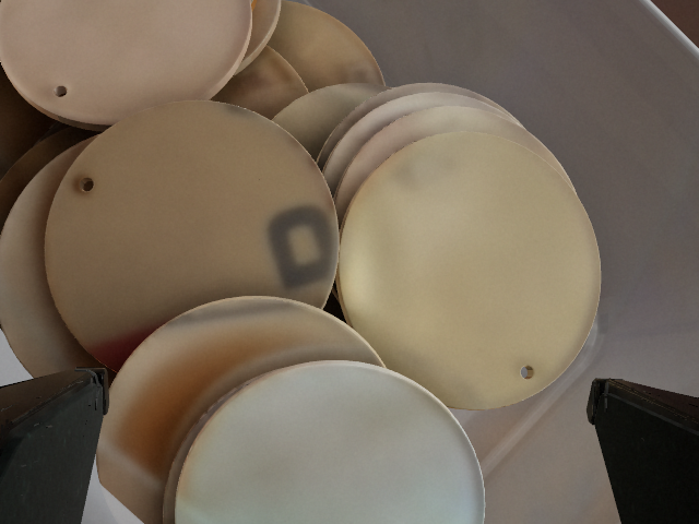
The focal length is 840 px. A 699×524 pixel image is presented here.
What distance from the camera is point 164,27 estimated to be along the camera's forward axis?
15.7 cm

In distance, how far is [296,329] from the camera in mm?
129

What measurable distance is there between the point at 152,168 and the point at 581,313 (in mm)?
79

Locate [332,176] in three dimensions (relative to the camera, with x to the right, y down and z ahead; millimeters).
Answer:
(-3, -15, 145)

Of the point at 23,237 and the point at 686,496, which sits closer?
the point at 686,496

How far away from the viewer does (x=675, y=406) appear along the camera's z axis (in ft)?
0.28

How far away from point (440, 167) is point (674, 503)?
0.253ft

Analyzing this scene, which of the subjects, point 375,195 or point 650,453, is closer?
point 650,453

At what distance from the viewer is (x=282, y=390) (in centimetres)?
12.6

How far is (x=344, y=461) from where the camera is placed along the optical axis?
0.424 feet

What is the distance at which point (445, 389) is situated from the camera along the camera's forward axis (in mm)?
141

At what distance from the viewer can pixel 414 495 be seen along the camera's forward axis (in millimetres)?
131

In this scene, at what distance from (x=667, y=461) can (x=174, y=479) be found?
3.04 inches

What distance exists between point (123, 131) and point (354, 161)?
0.129 feet

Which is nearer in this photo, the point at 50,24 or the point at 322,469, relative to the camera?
the point at 322,469

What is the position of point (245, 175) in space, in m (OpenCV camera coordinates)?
(-0.017, -0.014, 0.140)

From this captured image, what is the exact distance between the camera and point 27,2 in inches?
6.25
